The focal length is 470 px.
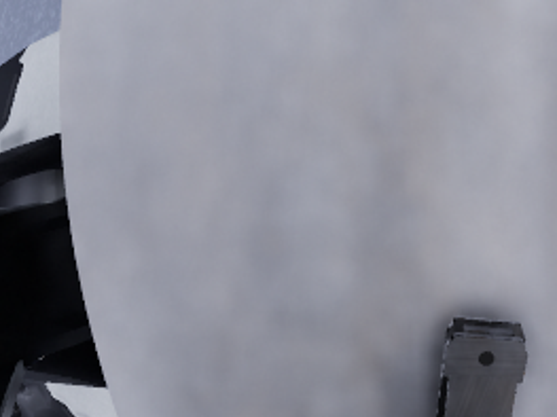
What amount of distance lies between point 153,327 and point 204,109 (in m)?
0.084

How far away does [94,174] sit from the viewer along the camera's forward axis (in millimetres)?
180

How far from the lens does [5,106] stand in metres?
0.575

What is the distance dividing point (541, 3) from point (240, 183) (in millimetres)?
112

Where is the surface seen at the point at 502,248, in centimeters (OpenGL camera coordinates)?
(6.9, -1.1, -13.3)

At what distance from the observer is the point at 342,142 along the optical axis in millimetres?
146

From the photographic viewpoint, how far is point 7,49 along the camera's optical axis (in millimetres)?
1029

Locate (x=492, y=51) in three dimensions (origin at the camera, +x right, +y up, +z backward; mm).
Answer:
(60, 50, -127)

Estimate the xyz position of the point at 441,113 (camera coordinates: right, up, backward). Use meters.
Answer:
(0.047, 0.030, -0.135)

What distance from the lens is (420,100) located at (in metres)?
0.136

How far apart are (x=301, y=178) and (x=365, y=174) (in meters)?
0.021

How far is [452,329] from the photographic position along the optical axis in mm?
136

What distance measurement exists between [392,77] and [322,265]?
0.064 m

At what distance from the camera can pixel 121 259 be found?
0.592 feet

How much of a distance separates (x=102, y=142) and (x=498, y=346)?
15.9cm

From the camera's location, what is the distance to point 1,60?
1040 mm

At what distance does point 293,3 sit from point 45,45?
0.548 meters

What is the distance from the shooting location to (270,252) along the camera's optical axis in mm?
159
